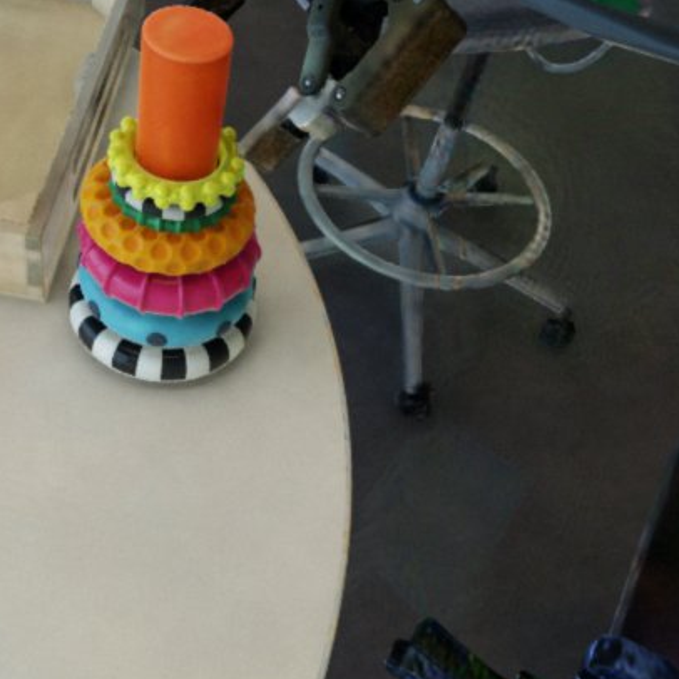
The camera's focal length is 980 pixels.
How far off is the lime green bumpy ring @ <173, 193> from whoever took this picture? I need it in centimetres. Roughly is fine. Answer in JSON.
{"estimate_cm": 46}

Find the depth of the swivel chair @ <415, 199>. I need it in centimetres. Roughly is fine. Answer in JSON.
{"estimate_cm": 189}

Which of the surface at <320, 44> and the surface at <104, 444> is the camera farther from? Answer in JSON.
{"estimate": "surface at <104, 444>"}

What's the range from the camera to the orange ring @ <106, 219>? I need it in centimetres. Roughly is fine. Answer in JSON.
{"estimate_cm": 48}

In the actual world, the surface at <104, 444> is how far from the orange ring @ <106, 219>? I need it in centimetres. Roughly is fine. Answer in JSON.
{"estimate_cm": 12}

What is the range offset of the surface at <81, 27> behind the orange stacking post @ <191, 71>? I need it in centimetres. Roughly is fine. Answer in JSON.
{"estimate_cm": 30}

